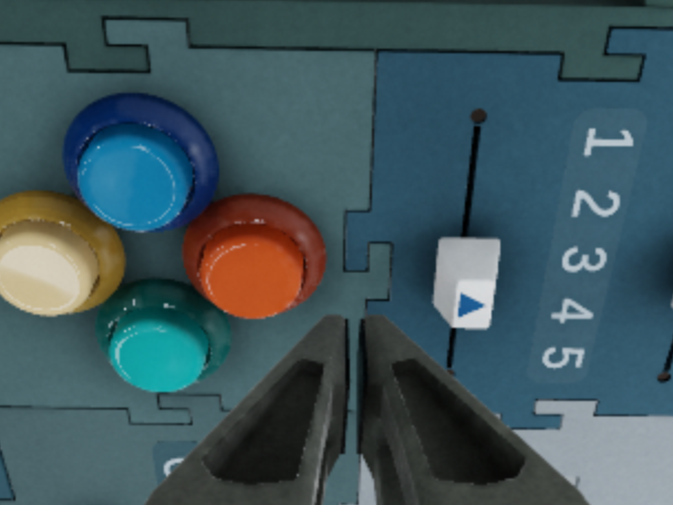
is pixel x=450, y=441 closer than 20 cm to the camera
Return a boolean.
True
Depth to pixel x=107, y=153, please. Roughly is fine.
Approx. 16 cm.
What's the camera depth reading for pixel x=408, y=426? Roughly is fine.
Approx. 11 cm.
